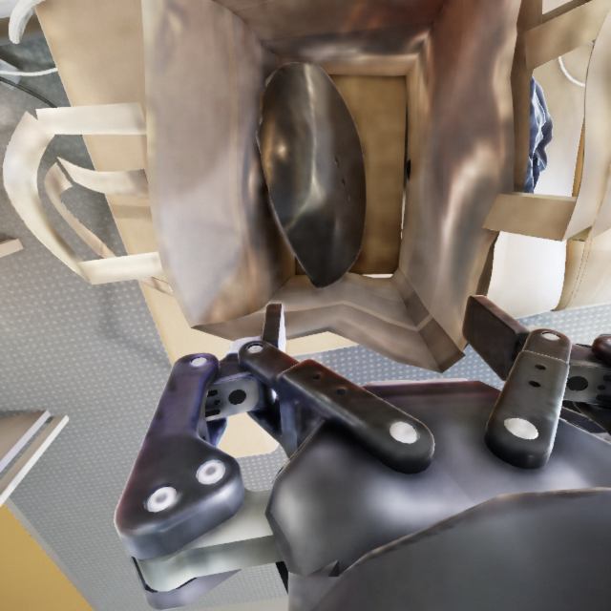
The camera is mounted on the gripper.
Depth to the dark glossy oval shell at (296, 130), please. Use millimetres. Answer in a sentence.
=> From where the picture was taken, the dark glossy oval shell at (296, 130) is about 334 millimeters away.
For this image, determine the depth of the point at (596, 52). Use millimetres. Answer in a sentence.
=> By my estimate, the point at (596, 52) is 135 millimeters from the camera.
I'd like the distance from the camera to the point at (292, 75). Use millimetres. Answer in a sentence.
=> From the viewpoint of this photo, the point at (292, 75) is 350 millimeters away.
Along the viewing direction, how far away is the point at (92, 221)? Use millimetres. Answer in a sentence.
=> From where the picture was taken, the point at (92, 221) is about 1006 millimeters away.
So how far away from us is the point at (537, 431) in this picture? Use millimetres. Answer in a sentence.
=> The distance from the camera to the point at (537, 431) is 70 millimeters.
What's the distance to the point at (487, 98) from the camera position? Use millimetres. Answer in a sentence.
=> By my estimate, the point at (487, 98) is 213 millimeters from the camera.
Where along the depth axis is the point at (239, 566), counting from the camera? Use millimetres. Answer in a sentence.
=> The estimated depth of the point at (239, 566) from the camera is 67 millimeters.
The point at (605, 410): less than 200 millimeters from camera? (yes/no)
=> Yes
